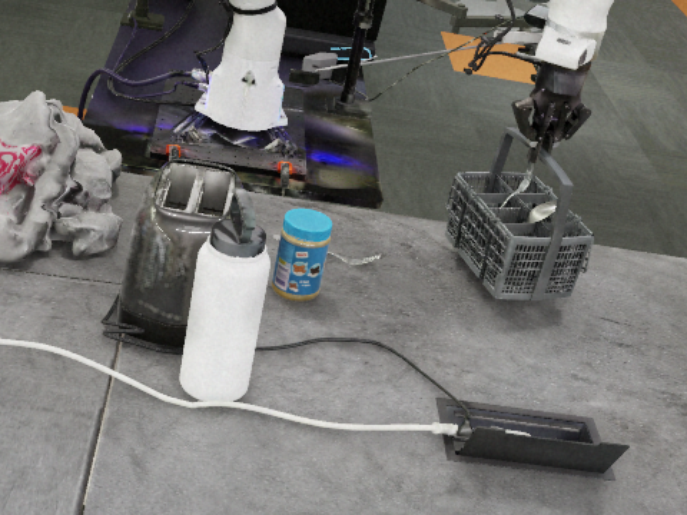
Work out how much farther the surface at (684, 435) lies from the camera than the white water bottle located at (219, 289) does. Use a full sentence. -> The extra depth of the surface at (684, 435) over the white water bottle located at (219, 289) is 0.2 metres.
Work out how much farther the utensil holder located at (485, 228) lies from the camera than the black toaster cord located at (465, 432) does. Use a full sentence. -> The extra depth of the utensil holder located at (485, 228) over the black toaster cord located at (465, 432) is 0.3 metres.
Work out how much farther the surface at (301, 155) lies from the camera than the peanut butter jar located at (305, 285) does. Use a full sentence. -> The extra depth of the surface at (301, 155) over the peanut butter jar located at (305, 285) is 0.6 metres.
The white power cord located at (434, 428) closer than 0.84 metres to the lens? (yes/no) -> No
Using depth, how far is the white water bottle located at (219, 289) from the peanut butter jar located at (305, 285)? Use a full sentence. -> The 3D distance between the white water bottle located at (219, 289) and the peanut butter jar located at (305, 285) comes to 0.3 metres.
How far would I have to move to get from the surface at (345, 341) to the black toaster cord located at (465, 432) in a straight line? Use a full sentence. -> Measured in 3D, the distance from the surface at (345, 341) to the black toaster cord located at (465, 432) is 0.2 metres.
